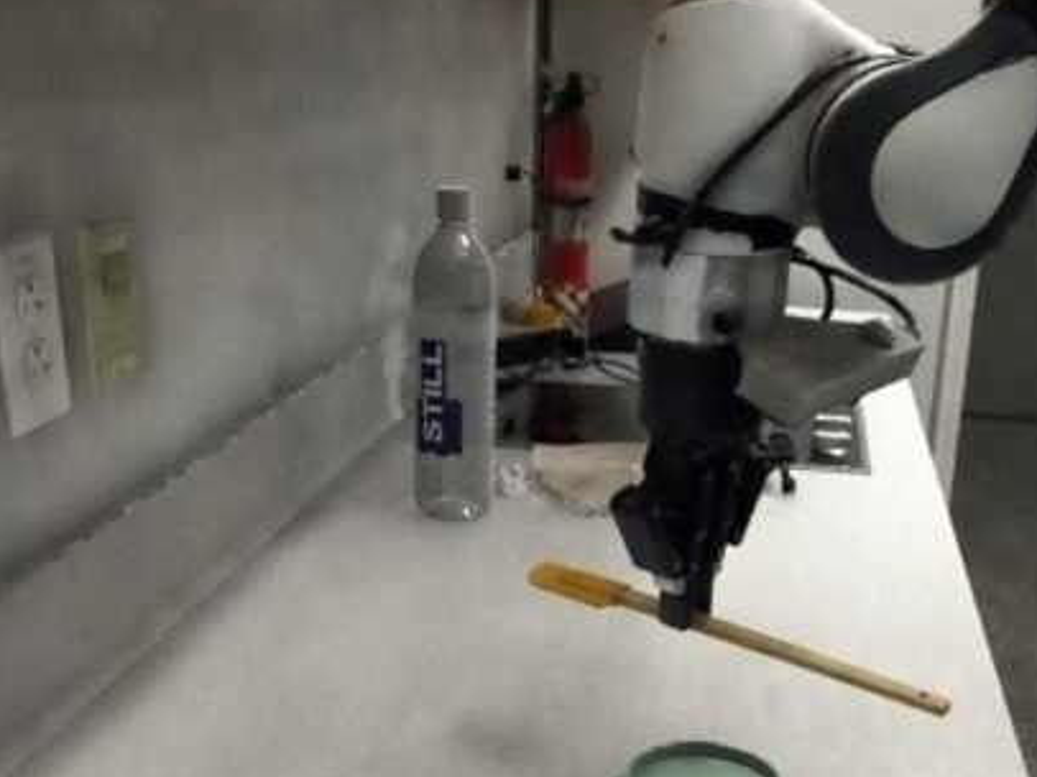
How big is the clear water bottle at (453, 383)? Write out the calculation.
Real size: about 26.0 cm
Opposite edges: (453, 224), (453, 520)
Size in the image = 520 - 224 = 296 px
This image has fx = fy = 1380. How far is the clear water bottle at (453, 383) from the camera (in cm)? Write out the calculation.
Depth = focal length * real size / size in the image = 1380 * 26.0 / 296 = 121.2 cm
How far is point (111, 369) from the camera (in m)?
0.939
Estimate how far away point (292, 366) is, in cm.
130.3
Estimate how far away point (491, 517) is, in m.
1.282
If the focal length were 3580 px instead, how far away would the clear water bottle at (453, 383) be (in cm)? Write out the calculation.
Depth = focal length * real size / size in the image = 3580 * 26.0 / 296 = 314.5 cm
